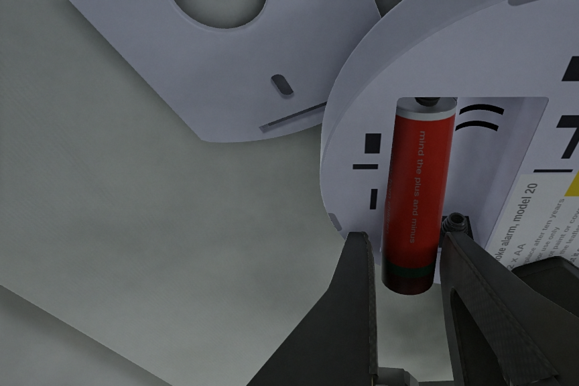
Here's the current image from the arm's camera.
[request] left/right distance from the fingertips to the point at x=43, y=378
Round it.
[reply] left: 18 cm
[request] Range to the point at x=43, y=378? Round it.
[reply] about 26 cm
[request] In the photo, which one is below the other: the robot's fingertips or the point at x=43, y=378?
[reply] the point at x=43, y=378
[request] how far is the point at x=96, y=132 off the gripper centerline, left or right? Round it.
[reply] left: 9 cm
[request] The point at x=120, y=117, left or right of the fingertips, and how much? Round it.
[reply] left: 8 cm
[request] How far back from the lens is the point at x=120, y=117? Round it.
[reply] about 14 cm
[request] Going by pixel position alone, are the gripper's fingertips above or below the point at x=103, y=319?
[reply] above
